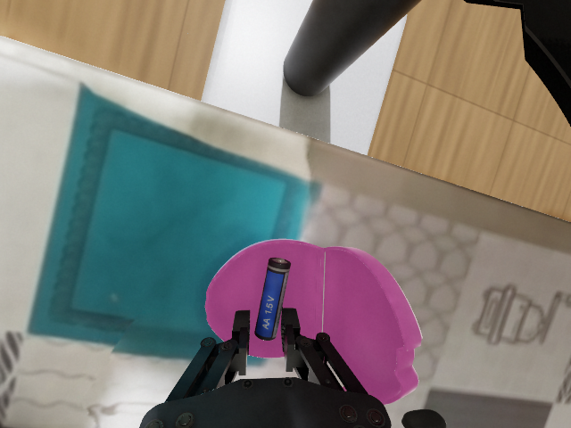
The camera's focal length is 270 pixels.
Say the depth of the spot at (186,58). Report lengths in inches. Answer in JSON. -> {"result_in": 34.6}
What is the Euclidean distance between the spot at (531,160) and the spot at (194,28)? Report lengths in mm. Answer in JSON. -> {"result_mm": 1475}
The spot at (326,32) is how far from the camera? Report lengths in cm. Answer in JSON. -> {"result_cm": 44.5}
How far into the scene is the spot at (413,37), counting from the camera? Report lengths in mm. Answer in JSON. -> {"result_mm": 1028}
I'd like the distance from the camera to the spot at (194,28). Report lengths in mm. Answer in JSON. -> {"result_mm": 872}
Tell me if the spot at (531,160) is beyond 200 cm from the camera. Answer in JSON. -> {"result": false}
